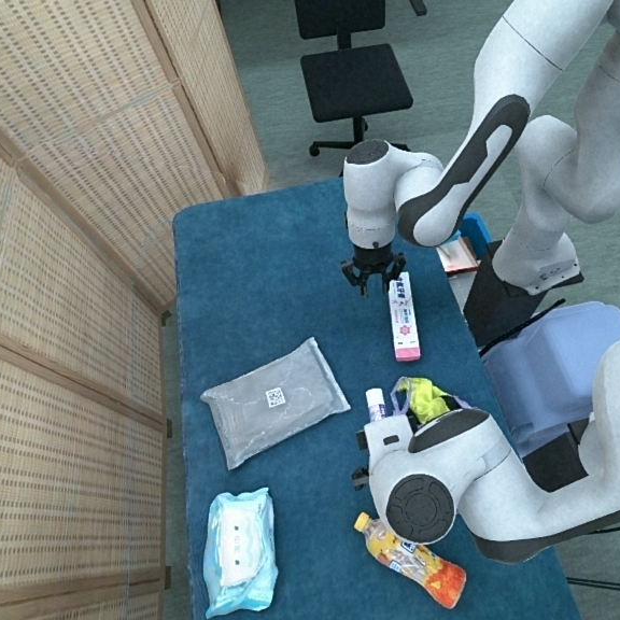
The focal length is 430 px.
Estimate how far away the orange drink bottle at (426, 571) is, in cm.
74.4
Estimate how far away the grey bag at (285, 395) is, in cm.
92.3
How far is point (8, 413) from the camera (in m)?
0.909
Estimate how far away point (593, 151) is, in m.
0.737
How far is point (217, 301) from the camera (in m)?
1.107
